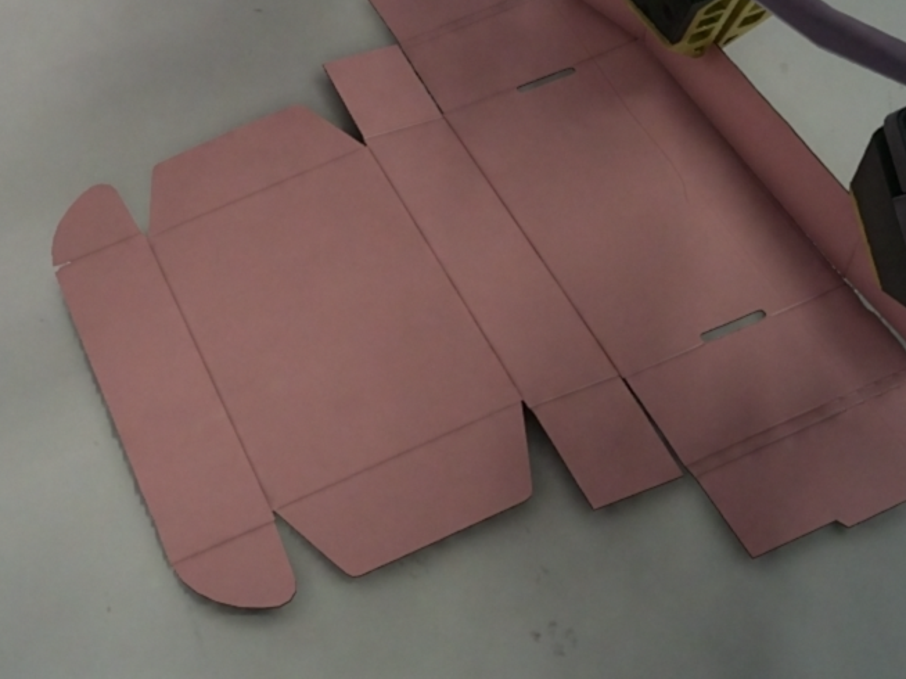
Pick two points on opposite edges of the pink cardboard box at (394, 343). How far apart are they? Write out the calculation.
Physical size ~ 28.8 cm
Edge pixels: (126, 451), (829, 171)
Apparent size = sqrt((829 - 126)**2 + (451 - 171)**2) = 757 px
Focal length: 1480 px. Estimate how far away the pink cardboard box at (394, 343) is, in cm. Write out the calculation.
Depth = focal length * physical size / apparent size = 1480 * 28.8 / 757 = 56.3 cm
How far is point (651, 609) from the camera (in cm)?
49.7
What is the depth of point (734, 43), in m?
0.653
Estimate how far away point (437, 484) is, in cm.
52.7
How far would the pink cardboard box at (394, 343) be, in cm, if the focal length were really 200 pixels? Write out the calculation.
Depth = focal length * physical size / apparent size = 200 * 28.8 / 757 = 7.6 cm
